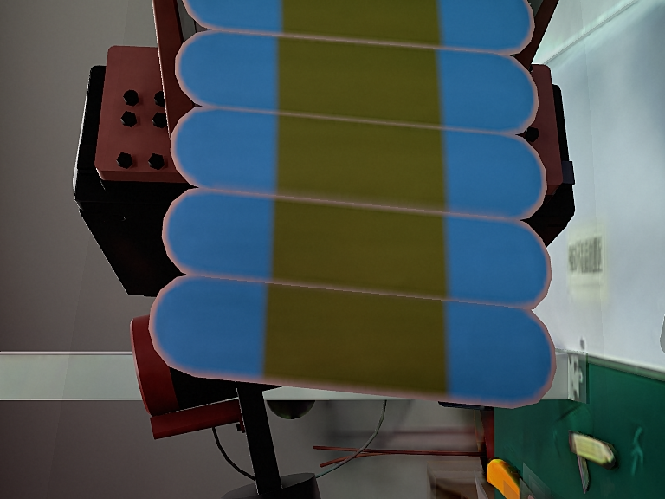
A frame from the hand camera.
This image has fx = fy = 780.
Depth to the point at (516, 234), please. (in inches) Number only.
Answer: 5.0
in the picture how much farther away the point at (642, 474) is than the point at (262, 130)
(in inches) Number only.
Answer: 16.3
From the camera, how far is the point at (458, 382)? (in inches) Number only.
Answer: 4.6
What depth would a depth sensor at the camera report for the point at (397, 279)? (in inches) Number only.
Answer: 4.8
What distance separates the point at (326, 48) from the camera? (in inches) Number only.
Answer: 5.3
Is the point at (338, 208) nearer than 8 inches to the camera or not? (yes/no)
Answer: yes
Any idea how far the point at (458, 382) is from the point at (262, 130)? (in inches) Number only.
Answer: 2.0
